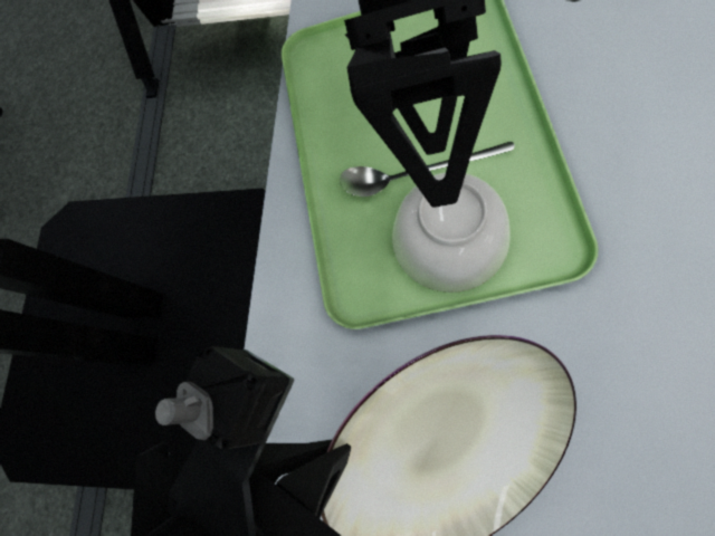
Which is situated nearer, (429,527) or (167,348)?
(429,527)

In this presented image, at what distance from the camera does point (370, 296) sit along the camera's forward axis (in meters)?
0.435

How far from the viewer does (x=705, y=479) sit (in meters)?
0.347

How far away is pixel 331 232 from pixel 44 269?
0.466 m

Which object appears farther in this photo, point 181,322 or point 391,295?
point 181,322

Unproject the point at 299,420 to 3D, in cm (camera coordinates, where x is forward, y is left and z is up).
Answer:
(41.7, 5.5, -14.7)

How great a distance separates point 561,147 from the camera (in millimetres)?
444

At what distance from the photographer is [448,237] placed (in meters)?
0.375

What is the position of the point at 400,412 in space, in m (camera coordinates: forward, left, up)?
(0.282, -0.028, -0.094)

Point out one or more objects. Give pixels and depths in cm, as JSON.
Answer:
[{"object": "metal spoon", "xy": [365, 178], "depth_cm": 46.8}, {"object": "bowl", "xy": [482, 243], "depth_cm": 37.3}]

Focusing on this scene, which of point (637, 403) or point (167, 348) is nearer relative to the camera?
point (637, 403)

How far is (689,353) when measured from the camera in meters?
0.374

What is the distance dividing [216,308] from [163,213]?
264mm

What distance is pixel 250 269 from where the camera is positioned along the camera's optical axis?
892 mm

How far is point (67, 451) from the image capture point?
85.5 cm

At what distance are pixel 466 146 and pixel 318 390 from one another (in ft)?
0.940

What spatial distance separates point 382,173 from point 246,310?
1.672 ft

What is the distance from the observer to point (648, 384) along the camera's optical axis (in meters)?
0.373
